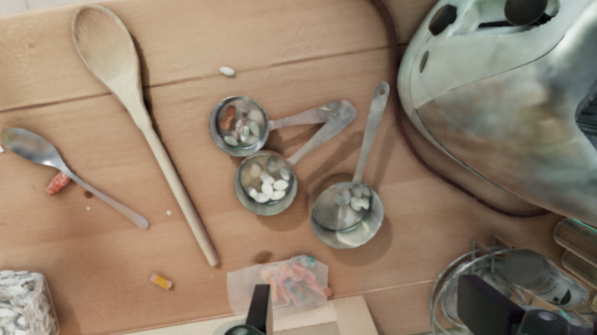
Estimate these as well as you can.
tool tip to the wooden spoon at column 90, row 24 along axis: 19cm
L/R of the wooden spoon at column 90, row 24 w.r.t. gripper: left
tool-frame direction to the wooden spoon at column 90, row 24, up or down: up
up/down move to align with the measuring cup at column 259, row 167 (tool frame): up by 4cm
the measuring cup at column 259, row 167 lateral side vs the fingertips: left
